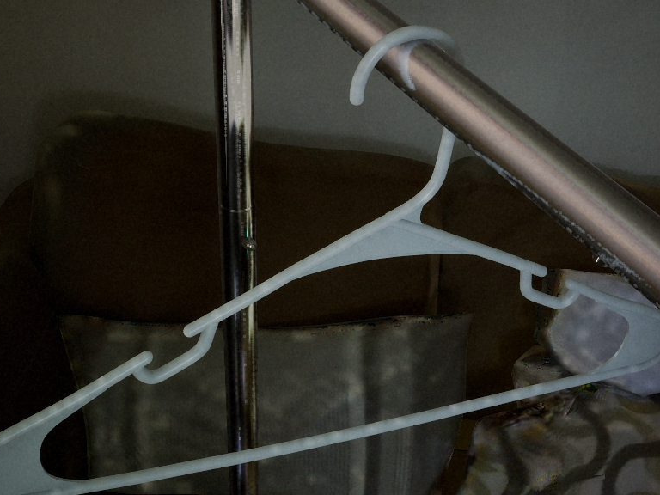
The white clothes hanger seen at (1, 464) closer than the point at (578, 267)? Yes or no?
Yes
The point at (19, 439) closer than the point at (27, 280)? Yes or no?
Yes
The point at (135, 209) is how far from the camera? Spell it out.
One hundred eighty-six centimetres
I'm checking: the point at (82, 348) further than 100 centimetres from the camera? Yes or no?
Yes
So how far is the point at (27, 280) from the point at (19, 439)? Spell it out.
One hundred thirty-seven centimetres
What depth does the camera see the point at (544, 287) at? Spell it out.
One hundred eighty-one centimetres
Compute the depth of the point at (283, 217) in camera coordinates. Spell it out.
One hundred eighty-seven centimetres
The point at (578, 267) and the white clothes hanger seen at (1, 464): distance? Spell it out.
One hundred forty-three centimetres
